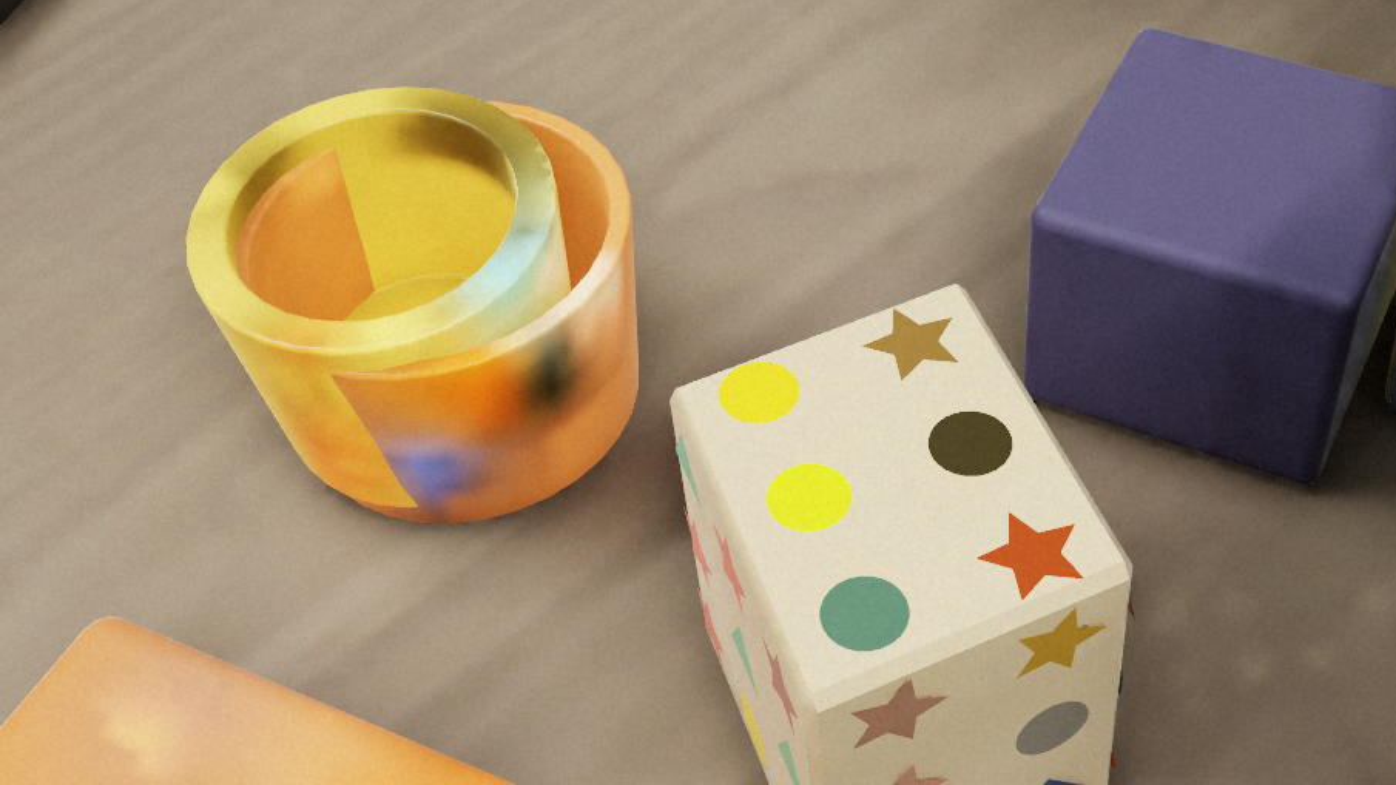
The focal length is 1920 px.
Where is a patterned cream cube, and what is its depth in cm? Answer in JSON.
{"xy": [903, 574], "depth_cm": 20.6}
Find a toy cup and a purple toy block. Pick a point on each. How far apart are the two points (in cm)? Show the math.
Toy cup: pixel (475, 236), depth ≈ 29.2 cm
Purple toy block: pixel (1214, 170), depth ≈ 26.0 cm
Gap in the image plane ≈ 10.6 cm
Depth gap = 29.2 - 26.0 = 3.2 cm
Total distance = sqrt(gap in the image plane^2 + depth gap^2) = sqrt(10.6^2 + 3.2^2) = 11.1 cm
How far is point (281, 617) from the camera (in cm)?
26.8
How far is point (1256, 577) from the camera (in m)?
0.26
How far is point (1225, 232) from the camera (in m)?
0.25
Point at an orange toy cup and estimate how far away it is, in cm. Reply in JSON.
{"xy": [443, 446], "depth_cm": 26.1}
